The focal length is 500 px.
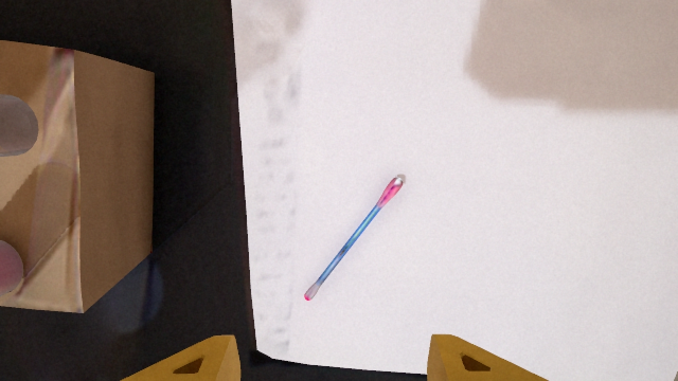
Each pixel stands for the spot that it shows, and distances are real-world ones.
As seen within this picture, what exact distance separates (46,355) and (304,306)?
0.15 m

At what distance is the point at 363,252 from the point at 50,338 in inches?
7.07

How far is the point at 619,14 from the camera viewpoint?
9.17 inches

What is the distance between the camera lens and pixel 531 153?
0.811 ft

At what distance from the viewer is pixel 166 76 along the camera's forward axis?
0.812 ft

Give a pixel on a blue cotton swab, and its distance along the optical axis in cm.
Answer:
[397,186], 24.7 cm

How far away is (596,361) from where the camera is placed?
0.27 meters

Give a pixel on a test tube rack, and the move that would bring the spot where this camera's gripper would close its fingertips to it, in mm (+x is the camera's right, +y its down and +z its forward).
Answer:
[73, 233], offset (-97, -17, 78)

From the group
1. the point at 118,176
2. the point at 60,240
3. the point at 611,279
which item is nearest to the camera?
the point at 60,240

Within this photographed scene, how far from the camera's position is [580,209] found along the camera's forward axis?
0.25 metres

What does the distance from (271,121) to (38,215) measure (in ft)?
0.35

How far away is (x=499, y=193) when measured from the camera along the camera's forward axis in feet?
0.82

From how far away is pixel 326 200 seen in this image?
25.5 cm

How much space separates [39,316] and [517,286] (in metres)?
0.26

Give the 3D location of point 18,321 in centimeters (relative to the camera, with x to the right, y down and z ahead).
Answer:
(-17.5, 7.2, 27.6)

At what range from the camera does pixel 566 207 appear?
9.90 inches

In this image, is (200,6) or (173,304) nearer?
(200,6)

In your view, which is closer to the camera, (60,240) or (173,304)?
(60,240)

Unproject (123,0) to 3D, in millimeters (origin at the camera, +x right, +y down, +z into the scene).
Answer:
(-103, -91, 241)
